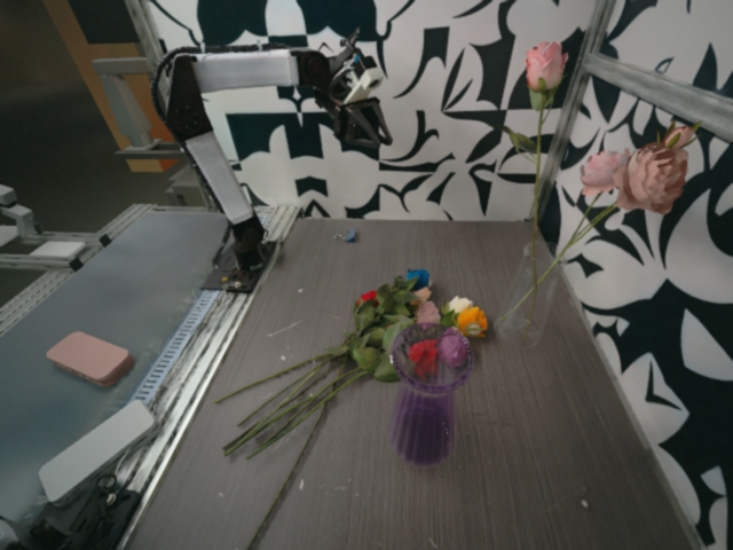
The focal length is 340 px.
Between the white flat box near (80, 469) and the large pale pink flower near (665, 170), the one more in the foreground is the large pale pink flower.
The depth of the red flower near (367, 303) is 27.3 inches.
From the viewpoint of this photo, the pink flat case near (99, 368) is 24.2 inches away.
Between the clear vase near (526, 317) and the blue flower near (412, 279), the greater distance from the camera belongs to the blue flower.
